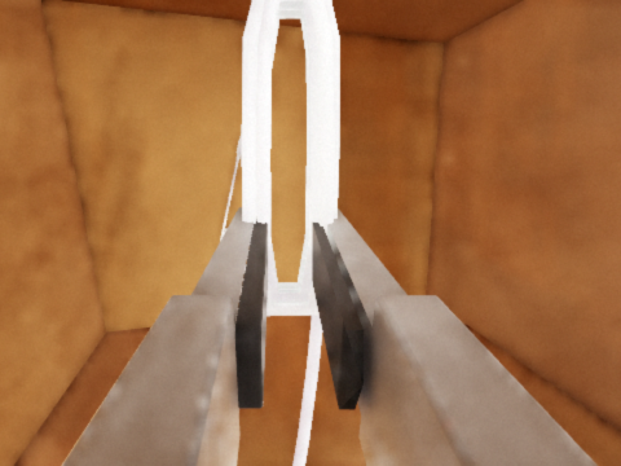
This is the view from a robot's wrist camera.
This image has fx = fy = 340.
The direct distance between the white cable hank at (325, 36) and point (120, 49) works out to 17 inches.
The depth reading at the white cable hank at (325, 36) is 3 inches.
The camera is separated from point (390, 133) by 19 inches.
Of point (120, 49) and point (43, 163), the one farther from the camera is point (120, 49).
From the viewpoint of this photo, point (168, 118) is 16 inches away.
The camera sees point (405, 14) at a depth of 15 inches.
